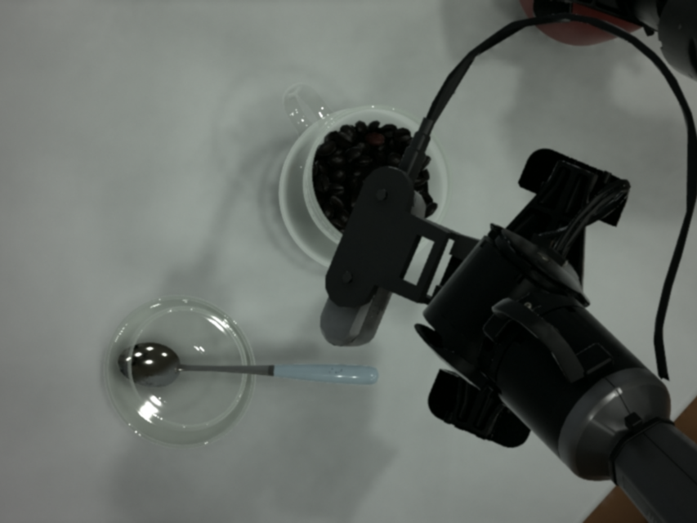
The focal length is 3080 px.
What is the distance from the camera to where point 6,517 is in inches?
69.20

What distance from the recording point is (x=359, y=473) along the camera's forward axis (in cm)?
182.2

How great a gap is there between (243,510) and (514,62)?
329 millimetres

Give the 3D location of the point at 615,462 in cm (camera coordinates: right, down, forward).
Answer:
(11.7, 8.8, 135.4)

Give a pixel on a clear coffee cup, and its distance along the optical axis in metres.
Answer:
[299, 216], 1.782 metres

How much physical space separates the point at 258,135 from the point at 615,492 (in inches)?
36.18

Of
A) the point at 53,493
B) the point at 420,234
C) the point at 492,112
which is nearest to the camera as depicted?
the point at 420,234

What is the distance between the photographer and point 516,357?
1.387m

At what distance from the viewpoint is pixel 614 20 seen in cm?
180.8

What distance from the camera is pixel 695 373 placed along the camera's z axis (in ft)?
6.214

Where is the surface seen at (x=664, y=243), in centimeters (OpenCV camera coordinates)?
(19.5, -1.1, 190.4)

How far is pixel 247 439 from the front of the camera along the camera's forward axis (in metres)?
1.806

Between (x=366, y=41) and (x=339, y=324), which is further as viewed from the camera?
(x=366, y=41)

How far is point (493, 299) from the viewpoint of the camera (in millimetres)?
1407

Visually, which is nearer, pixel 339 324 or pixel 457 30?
pixel 339 324

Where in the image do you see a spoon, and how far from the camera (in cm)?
(145,371), 178.8 cm

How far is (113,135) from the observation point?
71.49 inches

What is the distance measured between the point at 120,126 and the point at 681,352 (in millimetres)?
373

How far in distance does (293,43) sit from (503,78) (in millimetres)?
134
